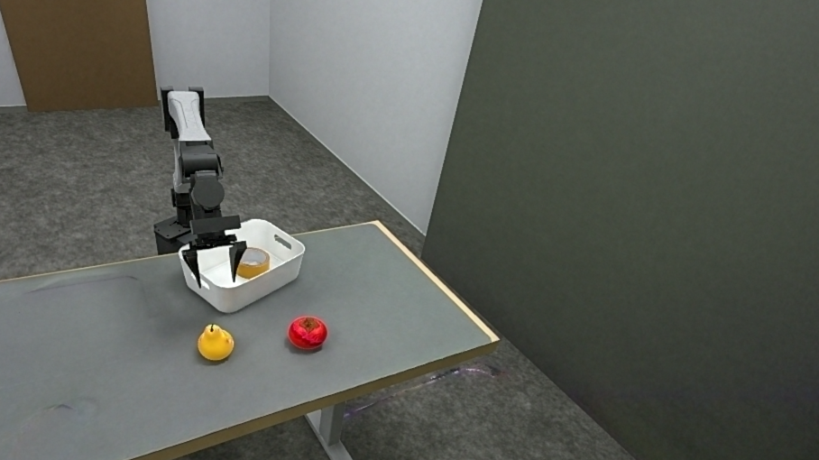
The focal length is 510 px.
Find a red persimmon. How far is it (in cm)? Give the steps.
Pixel: (305, 327)
Endpoints: (287, 332), (327, 332)
Apparent size = 327 - 287 = 40 px
True size: about 9.0 cm
Depth = focal length * true size / apparent size = 510 * 9.0 / 40 = 114.8 cm
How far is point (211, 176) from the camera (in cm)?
97.4
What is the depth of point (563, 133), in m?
1.984
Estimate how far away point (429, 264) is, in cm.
291.7
